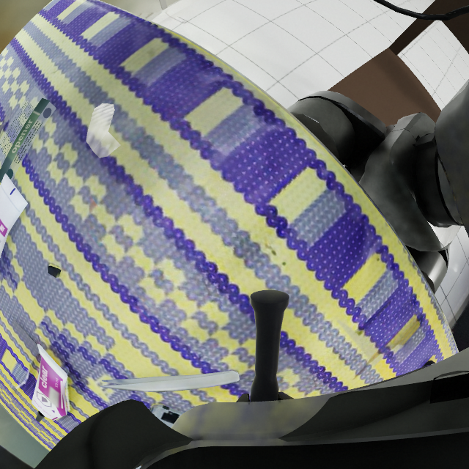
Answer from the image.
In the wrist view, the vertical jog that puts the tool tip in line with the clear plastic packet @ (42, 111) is one hundred eighty-four millimetres up.
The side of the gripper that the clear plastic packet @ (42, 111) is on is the left.
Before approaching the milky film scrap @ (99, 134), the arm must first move one hundred seven millimetres left and one hundred fifty-one millimetres up.
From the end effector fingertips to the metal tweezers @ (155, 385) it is eighty-eight millimetres.
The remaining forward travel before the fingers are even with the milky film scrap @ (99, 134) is forty-one millimetres.
